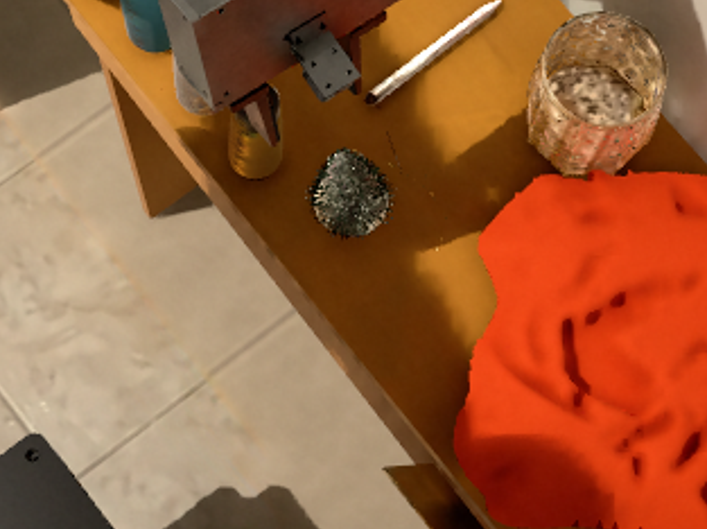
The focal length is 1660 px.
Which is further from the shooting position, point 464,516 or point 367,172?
point 464,516

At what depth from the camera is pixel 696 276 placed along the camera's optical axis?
3.842 ft

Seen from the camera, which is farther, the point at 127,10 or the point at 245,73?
the point at 127,10

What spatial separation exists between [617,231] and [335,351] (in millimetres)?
254

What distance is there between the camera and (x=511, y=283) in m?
1.185

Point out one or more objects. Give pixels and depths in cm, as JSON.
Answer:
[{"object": "speckled beige container", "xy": [579, 111], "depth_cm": 125.9}, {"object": "orange fabric garment", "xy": [690, 356], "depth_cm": 115.6}, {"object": "white pen", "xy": [391, 82], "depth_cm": 125.3}, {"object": "miniature green frosted tree", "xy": [358, 188], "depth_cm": 112.8}]

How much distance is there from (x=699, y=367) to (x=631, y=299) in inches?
2.68

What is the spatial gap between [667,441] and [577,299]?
11.6 centimetres

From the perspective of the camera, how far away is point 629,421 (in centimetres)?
114.0

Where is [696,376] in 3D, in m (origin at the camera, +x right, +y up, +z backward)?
(0.237, -0.077, -1.148)

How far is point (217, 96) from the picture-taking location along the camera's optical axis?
0.998 metres

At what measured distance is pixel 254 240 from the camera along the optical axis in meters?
1.304

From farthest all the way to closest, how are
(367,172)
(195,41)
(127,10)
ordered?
(127,10) → (367,172) → (195,41)

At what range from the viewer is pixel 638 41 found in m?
1.183

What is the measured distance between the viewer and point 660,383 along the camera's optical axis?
3.769 ft

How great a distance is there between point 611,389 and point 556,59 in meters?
0.255

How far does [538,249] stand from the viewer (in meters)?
1.174

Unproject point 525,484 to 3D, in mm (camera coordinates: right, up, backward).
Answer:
(118, -151, -1135)
